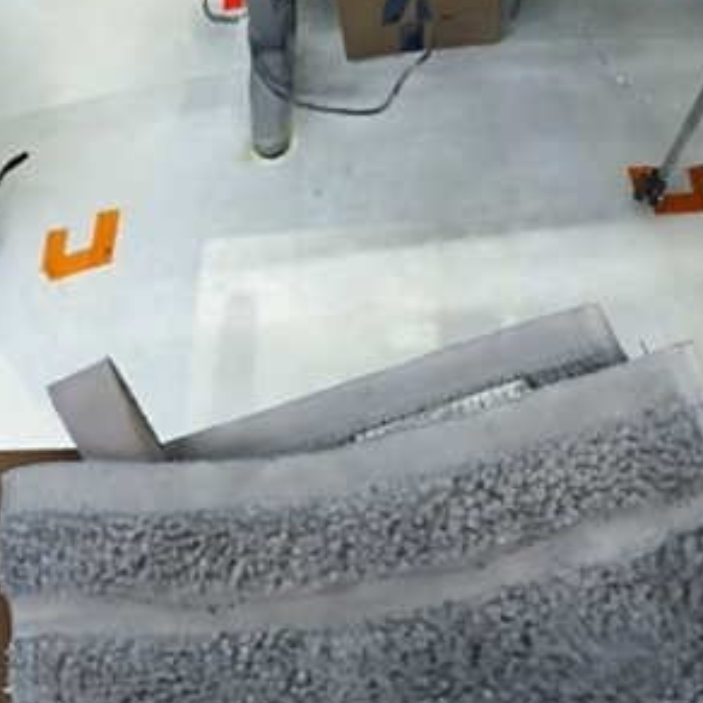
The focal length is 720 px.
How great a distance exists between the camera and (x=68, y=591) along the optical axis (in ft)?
0.457

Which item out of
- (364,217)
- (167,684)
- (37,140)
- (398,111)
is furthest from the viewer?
(37,140)

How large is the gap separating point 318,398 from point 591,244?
1054mm

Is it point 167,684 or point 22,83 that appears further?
point 22,83

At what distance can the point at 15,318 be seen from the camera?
1.231 meters

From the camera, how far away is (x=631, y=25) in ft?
4.401

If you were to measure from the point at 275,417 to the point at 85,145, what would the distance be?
139.7cm

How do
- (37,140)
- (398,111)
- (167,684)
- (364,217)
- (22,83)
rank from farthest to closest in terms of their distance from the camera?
(22,83), (37,140), (398,111), (364,217), (167,684)

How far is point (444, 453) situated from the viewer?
14.4 cm

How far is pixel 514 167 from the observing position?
1214 mm

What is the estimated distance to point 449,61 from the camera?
1.346 m

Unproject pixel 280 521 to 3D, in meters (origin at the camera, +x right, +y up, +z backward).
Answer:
(-0.015, -0.035, -0.148)

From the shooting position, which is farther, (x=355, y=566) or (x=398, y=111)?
(x=398, y=111)

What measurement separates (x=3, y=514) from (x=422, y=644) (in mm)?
99

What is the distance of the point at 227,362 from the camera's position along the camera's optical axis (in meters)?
1.131

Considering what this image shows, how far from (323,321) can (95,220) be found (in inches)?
20.12

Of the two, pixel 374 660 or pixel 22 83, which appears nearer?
pixel 374 660

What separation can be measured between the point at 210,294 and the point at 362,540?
107.9 centimetres

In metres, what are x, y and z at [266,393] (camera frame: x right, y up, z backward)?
(-0.131, -0.064, -1.099)

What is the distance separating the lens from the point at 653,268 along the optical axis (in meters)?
1.096

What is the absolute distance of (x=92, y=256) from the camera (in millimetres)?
1260

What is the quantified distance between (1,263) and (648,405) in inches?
54.42

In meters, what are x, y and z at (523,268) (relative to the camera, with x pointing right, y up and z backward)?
(0.274, 0.134, -1.127)
